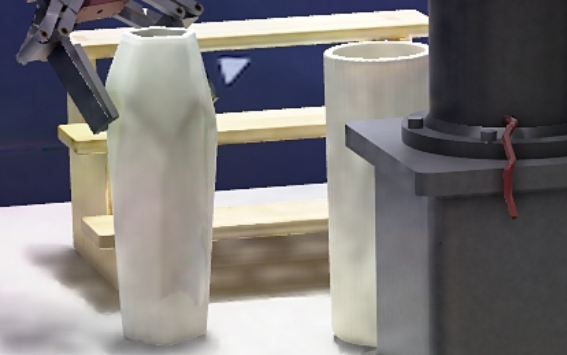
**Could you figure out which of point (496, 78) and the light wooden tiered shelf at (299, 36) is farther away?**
The light wooden tiered shelf at (299, 36).

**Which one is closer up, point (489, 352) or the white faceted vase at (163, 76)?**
Point (489, 352).

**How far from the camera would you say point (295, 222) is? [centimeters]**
280 cm.

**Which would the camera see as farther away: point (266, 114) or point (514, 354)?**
Point (266, 114).

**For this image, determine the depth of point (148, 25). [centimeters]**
274 cm.

